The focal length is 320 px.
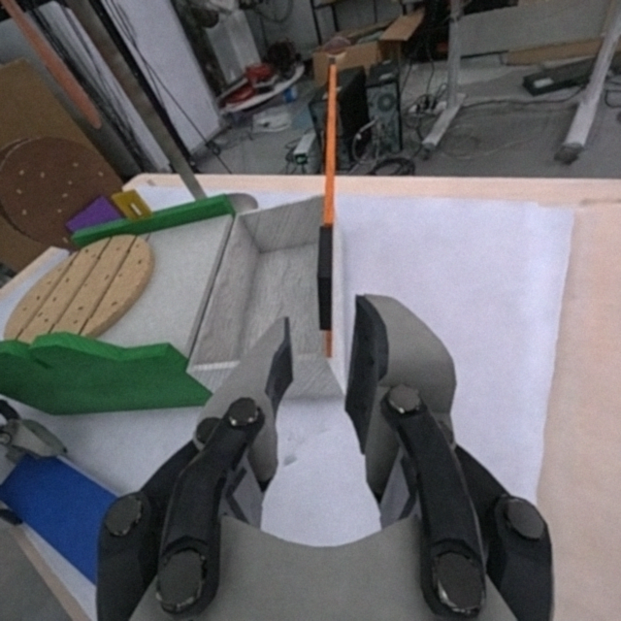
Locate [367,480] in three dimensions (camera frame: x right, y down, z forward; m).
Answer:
(0.018, 0.053, 0.100)

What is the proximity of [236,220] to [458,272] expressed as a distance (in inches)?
9.91

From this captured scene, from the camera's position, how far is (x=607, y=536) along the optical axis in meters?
0.20

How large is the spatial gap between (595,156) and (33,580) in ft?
7.79

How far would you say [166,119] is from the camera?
55.01 inches

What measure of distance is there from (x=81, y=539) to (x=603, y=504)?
37.7 cm

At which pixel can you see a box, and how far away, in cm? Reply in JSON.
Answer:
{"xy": [266, 269], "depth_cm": 40.7}

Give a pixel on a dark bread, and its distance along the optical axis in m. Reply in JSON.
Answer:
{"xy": [80, 178], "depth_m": 0.519}

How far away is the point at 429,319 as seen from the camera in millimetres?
302

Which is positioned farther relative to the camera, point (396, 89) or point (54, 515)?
point (396, 89)

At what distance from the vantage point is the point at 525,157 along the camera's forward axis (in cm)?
138.9

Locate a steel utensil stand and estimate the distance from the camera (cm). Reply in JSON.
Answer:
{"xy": [171, 151], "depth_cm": 43.0}

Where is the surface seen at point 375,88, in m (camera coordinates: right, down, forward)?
(0.305, -1.031, 1.495)

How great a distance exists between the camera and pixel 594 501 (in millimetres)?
210

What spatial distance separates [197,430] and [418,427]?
5.5 cm

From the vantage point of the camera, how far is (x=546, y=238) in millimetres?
325

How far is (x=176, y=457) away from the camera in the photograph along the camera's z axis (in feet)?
0.28

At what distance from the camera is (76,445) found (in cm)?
33.1

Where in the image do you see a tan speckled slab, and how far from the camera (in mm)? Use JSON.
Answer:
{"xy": [84, 266], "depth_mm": 373}

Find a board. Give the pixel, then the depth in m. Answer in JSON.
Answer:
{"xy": [73, 363], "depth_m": 0.255}

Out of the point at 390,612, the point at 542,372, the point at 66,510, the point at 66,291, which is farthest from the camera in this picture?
the point at 66,291

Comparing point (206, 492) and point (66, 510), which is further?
point (66, 510)
